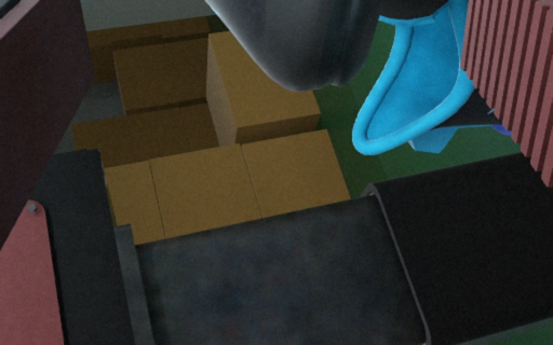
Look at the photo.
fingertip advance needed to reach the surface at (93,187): 331 millimeters
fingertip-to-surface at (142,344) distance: 408 millimeters
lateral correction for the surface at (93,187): Left
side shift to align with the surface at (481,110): Right 102 millimeters
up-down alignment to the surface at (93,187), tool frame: Down 251 millimeters
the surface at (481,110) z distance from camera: 303 millimeters
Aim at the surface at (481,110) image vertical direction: Down
